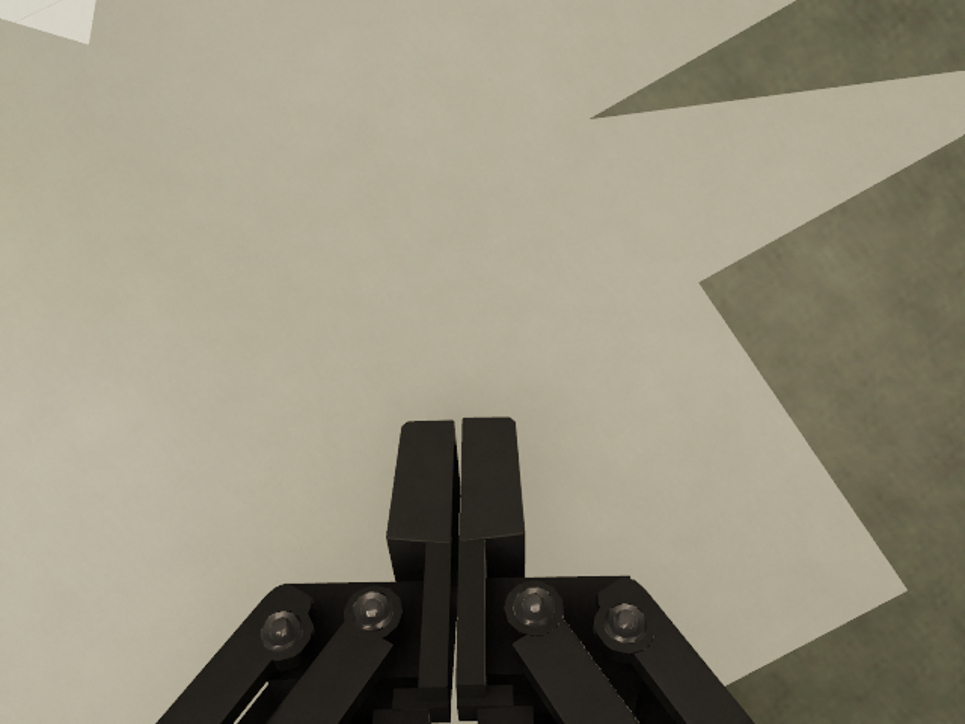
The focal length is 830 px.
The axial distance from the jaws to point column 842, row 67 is 2 inches.
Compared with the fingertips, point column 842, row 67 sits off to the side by 2 inches right.
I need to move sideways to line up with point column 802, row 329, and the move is 2 inches right.
